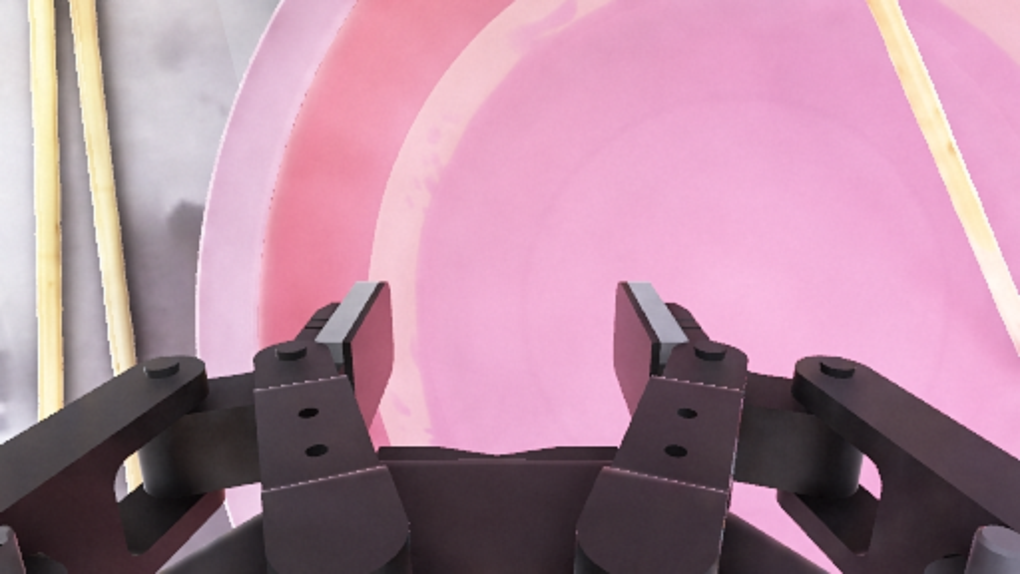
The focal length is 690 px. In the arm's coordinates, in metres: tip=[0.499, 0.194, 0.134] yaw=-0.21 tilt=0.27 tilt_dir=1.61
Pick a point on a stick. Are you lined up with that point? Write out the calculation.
Stick: pixel (52, 361)
Where the gripper would land: (533, 278)
Error right in the image ≈ -0.296 m
Error up in the image ≈ -0.054 m
Image right, in the arm's axes = (cos(yaw), sin(yaw)) = (cos(-0.21), sin(-0.21)) = (0.978, -0.208)
Image up, in the arm's axes = (-sin(yaw), cos(yaw)) = (0.208, 0.978)
Move = error right × image right + error up × image up = -0.296 × (0.978, -0.208) + (-0.054) × (0.208, 0.978) = (-0.301, 0.009) m
Target = tip + move = (0.499, 0.194) + (-0.301, 0.009) = (0.198, 0.203) m
Length of the move = √((-0.301)² + 0.009²) = 0.301 m
Lined up (within 0.02 m)? 0.301 ≥ 0.02, so no
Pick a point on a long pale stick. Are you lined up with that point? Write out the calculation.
Long pale stick: pixel (915, 74)
Where the gripper would land: (533, 278)
Error right in the image ≈ 0.165 m
Error up in the image ≈ 0.089 m
Image right, in the arm's axes = (cos(yaw), sin(yaw)) = (cos(-0.21), sin(-0.21)) = (0.978, -0.208)
Image up, in the arm's axes = (-sin(yaw), cos(yaw)) = (0.208, 0.978)
Move = error right × image right + error up × image up = 0.165 × (0.978, -0.208) + 0.089 × (0.208, 0.978) = (0.180, 0.053) m
Target = tip + move = (0.499, 0.194) + (0.180, 0.053) = (0.679, 0.247) m
Length of the move = √(0.180² + 0.053²) = 0.188 m
Lined up (within 0.02 m)? 0.188 ≥ 0.02, so no
